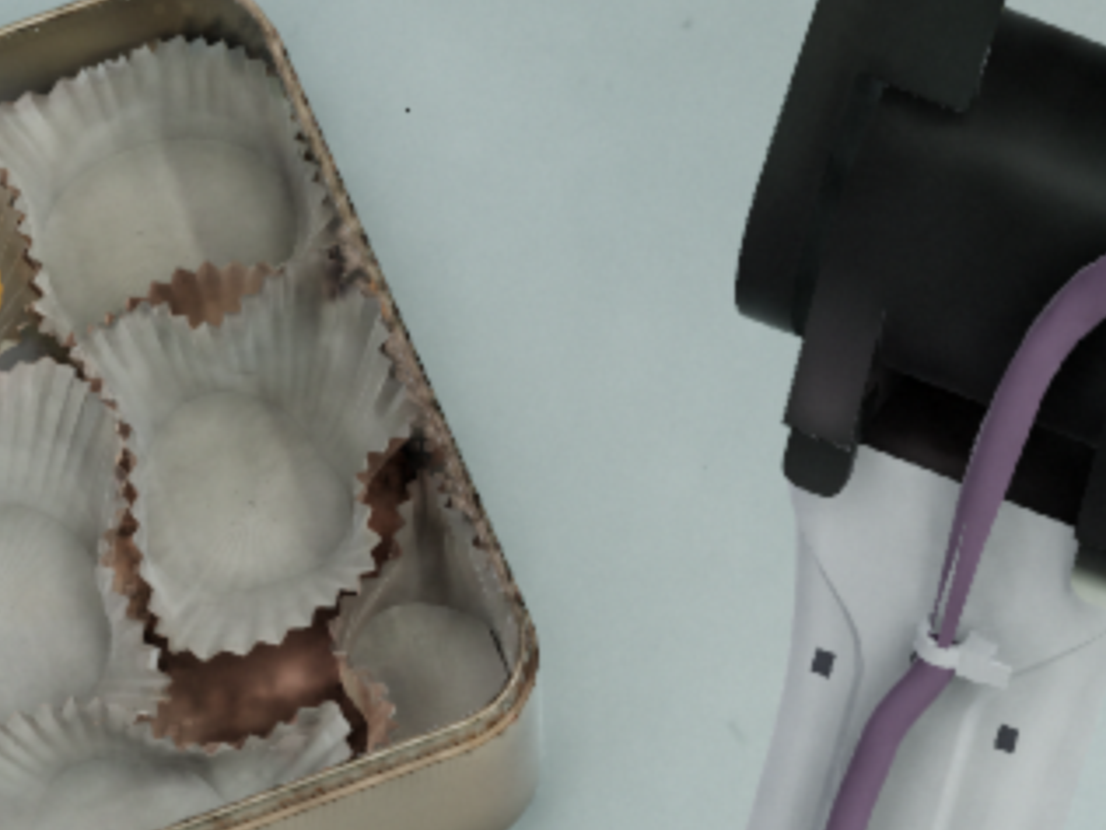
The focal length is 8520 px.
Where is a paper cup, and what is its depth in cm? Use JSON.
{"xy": [320, 418], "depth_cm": 177.1}
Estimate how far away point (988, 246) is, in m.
1.37
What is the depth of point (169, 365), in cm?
176.9
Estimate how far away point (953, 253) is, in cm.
136.9
